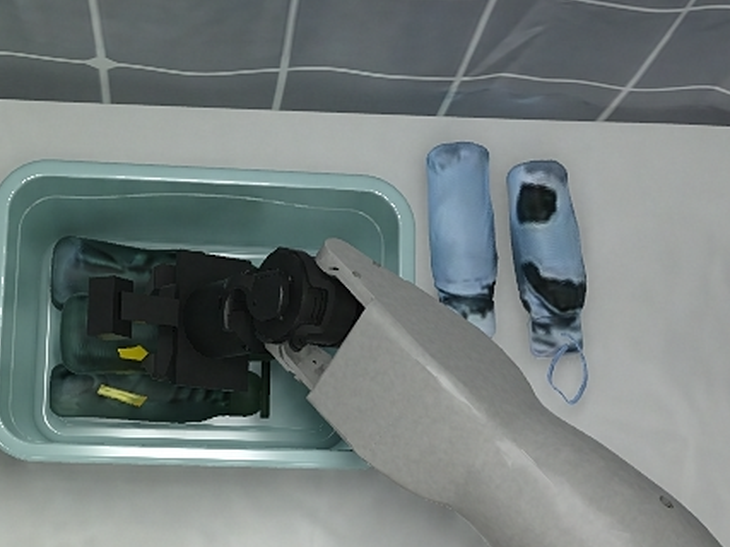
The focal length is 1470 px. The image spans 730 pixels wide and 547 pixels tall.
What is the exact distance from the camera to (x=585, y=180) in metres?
1.335

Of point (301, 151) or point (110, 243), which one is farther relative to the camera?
point (301, 151)

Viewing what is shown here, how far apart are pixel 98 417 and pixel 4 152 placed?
24.6 cm

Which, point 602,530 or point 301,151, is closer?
point 602,530

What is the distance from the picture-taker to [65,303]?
45.50 inches

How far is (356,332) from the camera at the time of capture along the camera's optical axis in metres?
0.964

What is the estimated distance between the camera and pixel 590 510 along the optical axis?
0.916 meters

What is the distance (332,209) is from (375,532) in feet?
0.937

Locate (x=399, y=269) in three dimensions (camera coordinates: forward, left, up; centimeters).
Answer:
(111.0, -2.6, 0.3)

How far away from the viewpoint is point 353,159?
1306 millimetres

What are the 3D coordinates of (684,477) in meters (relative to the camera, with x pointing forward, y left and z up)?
(1.297, -0.280, -0.179)

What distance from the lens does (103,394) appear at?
1.166 m

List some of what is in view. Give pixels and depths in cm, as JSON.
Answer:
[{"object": "light blue folded umbrella", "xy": [455, 233], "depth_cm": 125.6}]

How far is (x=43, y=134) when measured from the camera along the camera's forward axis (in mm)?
1268

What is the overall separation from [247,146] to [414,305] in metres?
0.362

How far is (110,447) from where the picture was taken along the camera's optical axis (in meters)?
1.052

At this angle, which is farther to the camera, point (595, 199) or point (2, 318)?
point (595, 199)

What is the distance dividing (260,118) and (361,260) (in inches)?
13.41
